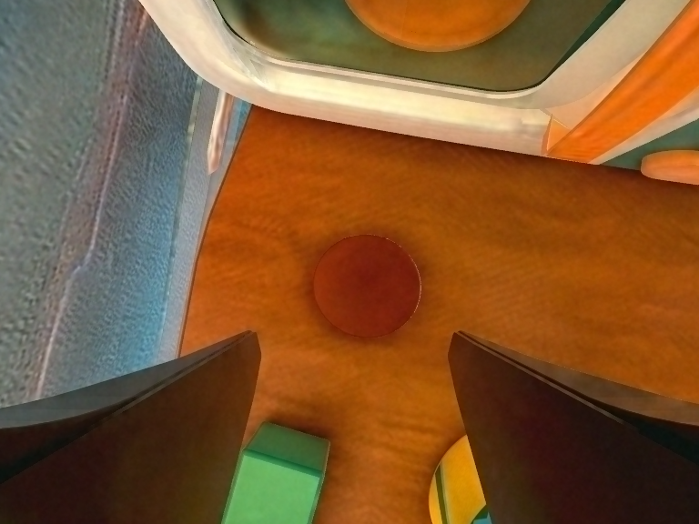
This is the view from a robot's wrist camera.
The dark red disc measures four centimetres across.
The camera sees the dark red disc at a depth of sixteen centimetres.
